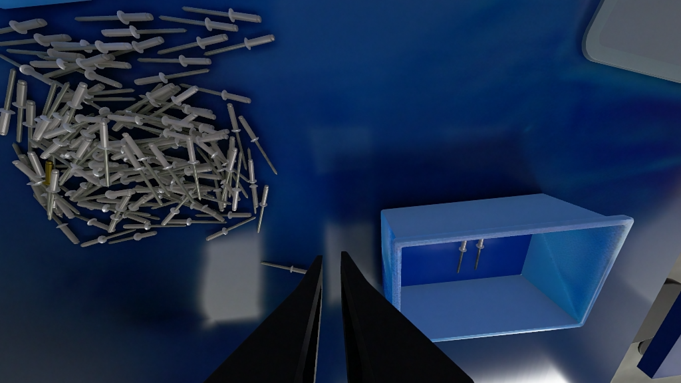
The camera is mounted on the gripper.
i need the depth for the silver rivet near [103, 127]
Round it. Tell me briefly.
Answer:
That's 12 cm.
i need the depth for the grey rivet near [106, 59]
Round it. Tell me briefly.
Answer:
That's 12 cm.
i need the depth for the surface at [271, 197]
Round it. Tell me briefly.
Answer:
That's 16 cm.
